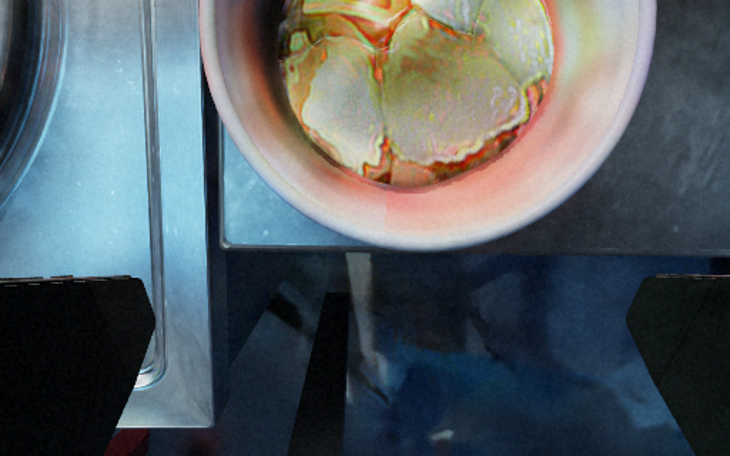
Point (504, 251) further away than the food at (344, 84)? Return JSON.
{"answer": true}
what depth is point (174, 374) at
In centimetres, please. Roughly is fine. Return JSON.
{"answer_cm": 42}
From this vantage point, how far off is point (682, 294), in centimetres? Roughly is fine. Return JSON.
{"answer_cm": 9}
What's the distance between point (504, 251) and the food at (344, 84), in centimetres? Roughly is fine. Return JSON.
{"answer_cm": 13}
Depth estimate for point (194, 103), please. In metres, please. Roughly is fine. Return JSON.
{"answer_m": 0.40}
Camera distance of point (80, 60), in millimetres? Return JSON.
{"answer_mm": 399}
